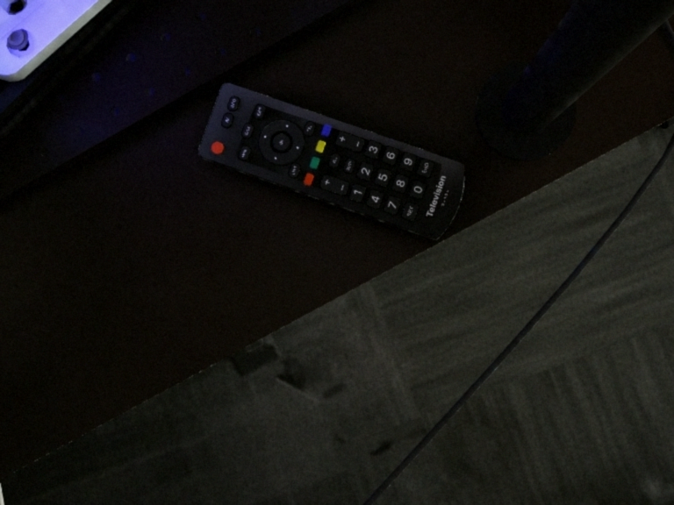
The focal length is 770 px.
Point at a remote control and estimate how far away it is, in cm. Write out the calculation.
Location: (355, 183)
Edge pixels: (209, 118), (458, 205)
Apparent span = sqrt((458 - 209)^2 + (205 - 118)^2) = 264 px
True span: about 16.1 cm
Depth = focal length * true span / apparent span = 770 * 16.1 / 264 = 47.0 cm
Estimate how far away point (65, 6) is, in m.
0.450
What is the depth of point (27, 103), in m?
0.476
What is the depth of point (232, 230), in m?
0.491
